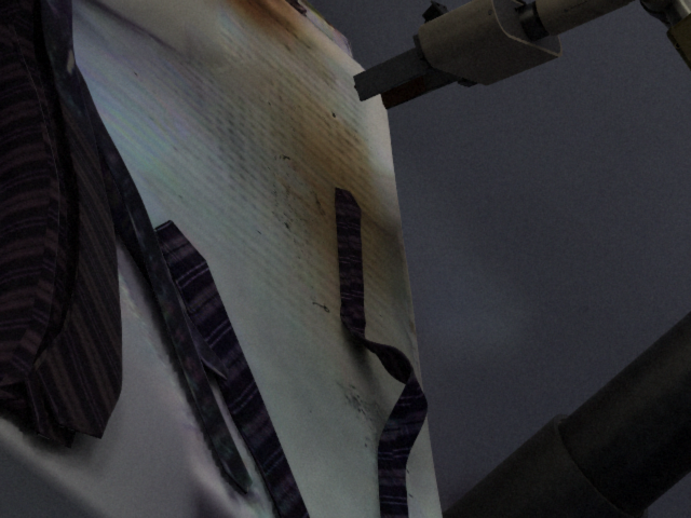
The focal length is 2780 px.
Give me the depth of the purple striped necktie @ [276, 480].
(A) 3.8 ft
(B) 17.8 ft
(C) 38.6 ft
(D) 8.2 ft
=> (D)
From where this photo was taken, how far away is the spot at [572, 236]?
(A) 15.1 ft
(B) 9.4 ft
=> (A)
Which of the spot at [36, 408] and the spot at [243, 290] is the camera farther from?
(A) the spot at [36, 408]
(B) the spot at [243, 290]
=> (B)
